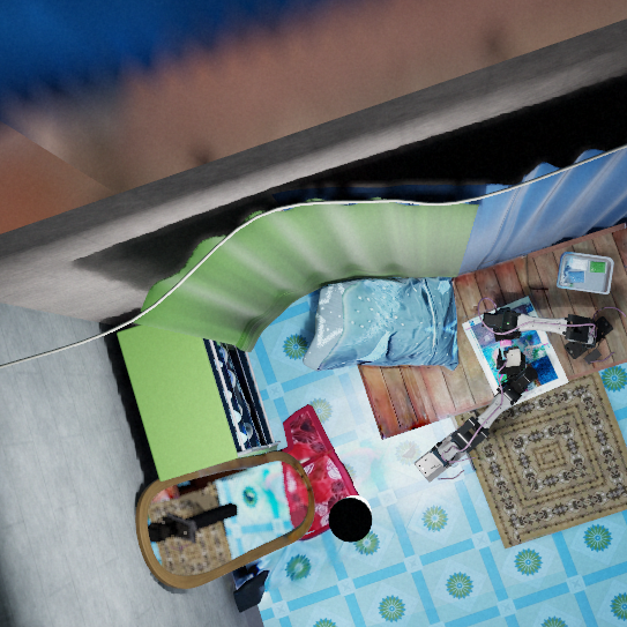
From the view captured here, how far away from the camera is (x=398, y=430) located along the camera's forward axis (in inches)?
157.33

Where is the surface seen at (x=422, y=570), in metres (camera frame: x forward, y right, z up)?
(4.330, 0.477, -1.131)

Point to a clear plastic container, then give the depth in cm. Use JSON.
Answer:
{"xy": [603, 283], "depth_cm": 402.0}

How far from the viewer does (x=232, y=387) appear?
3.793 metres

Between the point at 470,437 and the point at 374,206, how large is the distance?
1.377 m

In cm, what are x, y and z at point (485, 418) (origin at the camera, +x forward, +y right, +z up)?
(362.7, 63.1, -38.5)

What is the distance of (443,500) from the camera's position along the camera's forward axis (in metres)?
4.342

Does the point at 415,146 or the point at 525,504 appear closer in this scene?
the point at 415,146

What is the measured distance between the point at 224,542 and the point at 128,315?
3.049 ft

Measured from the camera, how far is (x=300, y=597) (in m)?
4.386

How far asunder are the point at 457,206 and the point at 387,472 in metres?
2.170

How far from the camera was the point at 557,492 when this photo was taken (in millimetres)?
4285

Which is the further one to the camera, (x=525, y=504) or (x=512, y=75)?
(x=525, y=504)

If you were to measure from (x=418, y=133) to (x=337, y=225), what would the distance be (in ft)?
1.689

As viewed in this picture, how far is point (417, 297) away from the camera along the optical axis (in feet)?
13.085

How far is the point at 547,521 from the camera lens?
428.0cm

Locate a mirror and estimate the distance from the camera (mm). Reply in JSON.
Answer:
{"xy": [210, 501], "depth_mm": 3718}

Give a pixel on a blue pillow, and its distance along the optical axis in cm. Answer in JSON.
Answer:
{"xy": [409, 321], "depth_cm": 397.0}

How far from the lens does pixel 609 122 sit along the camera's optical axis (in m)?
2.975

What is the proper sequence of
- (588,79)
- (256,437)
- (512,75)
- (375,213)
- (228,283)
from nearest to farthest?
(512,75) < (588,79) < (375,213) < (228,283) < (256,437)
